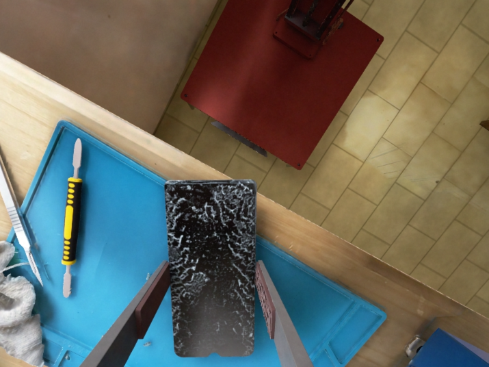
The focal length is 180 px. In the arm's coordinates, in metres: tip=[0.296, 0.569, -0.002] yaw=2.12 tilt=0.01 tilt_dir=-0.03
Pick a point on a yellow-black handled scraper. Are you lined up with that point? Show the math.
Yellow-black handled scraper: pixel (76, 203)
Spot straight below the gripper: (214, 260)
Offset right in the picture ≈ -0.122 m
Offset up in the picture ≈ 0.058 m
Picture right, in the arm's axes = (cos(yaw), sin(yaw)) = (cos(2.12), sin(2.12)) = (-0.522, 0.853)
Picture up, in the arm's axes = (-sin(yaw), cos(yaw)) = (-0.853, -0.522)
Move = offset right · picture right + offset up · picture up = -0.122 · (-0.522, 0.853) + 0.058 · (-0.853, -0.522) = (0.014, -0.134) m
New position = tip + move = (0.296, 0.569) + (0.014, -0.134) = (0.310, 0.435) m
Length of the move = √(0.014² + (-0.134)²) = 0.135 m
Lined up (within 0.02 m)? 0.135 ≥ 0.02, so no
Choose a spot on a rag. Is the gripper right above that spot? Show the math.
Rag: pixel (8, 328)
Spot straight below the gripper: (214, 260)
Offset right in the picture ≈ -0.196 m
Offset up in the picture ≈ -0.063 m
Picture right, in the arm's axes = (cos(yaw), sin(yaw)) = (cos(2.12), sin(2.12)) = (-0.522, 0.853)
Picture up, in the arm's axes = (-sin(yaw), cos(yaw)) = (-0.853, -0.522)
Move = offset right · picture right + offset up · picture up = -0.196 · (-0.522, 0.853) + (-0.063) · (-0.853, -0.522) = (0.156, -0.134) m
New position = tip + move = (0.296, 0.569) + (0.156, -0.134) = (0.452, 0.435) m
Length of the move = √(0.156² + (-0.134)²) = 0.206 m
Lined up (within 0.02 m)? 0.206 ≥ 0.02, so no
